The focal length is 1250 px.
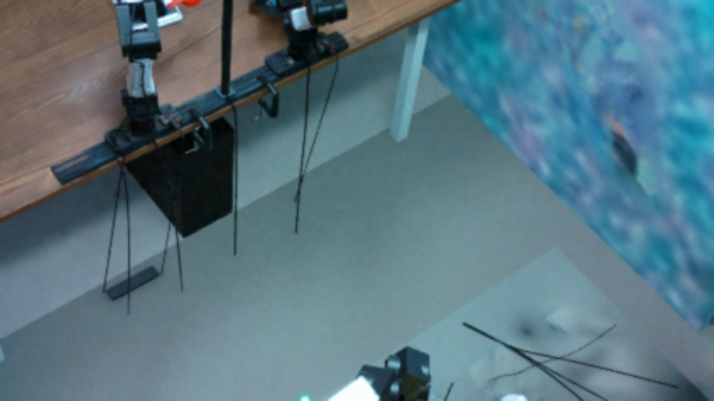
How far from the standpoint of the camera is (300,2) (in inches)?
133.77

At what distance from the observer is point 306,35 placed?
3.371m

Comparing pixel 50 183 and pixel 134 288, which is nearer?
pixel 50 183

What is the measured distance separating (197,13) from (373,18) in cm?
50.1

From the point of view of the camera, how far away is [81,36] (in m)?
3.431

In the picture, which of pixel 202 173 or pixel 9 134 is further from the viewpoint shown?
pixel 202 173

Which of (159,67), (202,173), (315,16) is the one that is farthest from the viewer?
(202,173)

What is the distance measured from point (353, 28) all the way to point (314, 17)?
492 millimetres

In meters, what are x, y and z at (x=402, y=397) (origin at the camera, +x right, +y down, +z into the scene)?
(0.097, 0.423, 2.675)

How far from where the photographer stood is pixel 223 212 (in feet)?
13.103

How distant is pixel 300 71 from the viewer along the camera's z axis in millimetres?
3431

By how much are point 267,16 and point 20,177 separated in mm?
861

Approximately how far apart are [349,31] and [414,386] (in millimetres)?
1284

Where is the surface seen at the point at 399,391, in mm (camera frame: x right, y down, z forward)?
(88, 397, 2580)

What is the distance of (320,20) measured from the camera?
308.0 centimetres

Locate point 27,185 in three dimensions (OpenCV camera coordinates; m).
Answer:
(-0.824, -0.037, 3.114)

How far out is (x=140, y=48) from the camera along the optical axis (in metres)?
2.883

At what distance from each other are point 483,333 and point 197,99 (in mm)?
1181

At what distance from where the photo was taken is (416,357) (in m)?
2.607

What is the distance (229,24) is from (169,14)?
0.444 metres

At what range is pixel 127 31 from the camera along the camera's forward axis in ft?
9.410

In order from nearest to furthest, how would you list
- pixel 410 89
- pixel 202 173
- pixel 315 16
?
pixel 315 16 → pixel 202 173 → pixel 410 89

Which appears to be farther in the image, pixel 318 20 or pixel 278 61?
pixel 278 61
